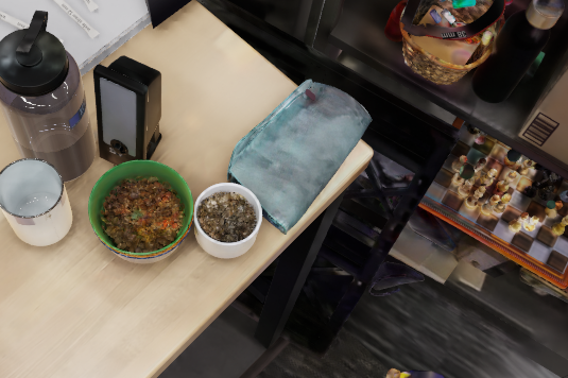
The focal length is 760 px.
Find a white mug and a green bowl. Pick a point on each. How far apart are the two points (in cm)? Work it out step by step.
White mug: at (34, 206), depth ≈ 91.7 cm
Green bowl: at (159, 168), depth ≈ 90.3 cm
Gap across the image ≈ 15.9 cm
Depth gap = 91.7 - 90.3 = 1.4 cm
Total distance = √(gap across the image² + depth gap²) = √(15.9² + 1.4²) = 16.0 cm
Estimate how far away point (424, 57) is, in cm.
128.5
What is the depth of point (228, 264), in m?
0.931
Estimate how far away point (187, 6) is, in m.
1.061
